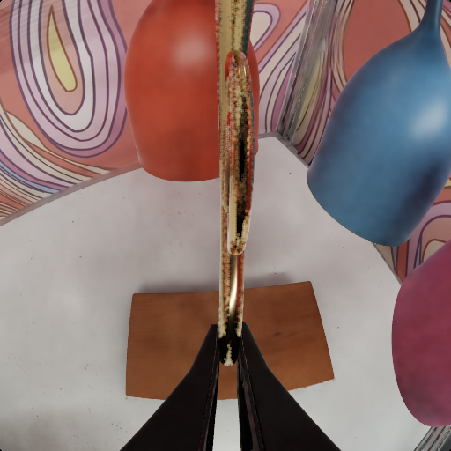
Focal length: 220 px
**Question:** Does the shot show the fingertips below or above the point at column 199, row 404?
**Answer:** above

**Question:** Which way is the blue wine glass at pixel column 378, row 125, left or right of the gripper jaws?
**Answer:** right

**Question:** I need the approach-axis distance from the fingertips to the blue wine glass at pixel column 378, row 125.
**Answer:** roughly 0.6 inches

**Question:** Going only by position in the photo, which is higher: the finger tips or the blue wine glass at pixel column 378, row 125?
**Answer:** the blue wine glass at pixel column 378, row 125

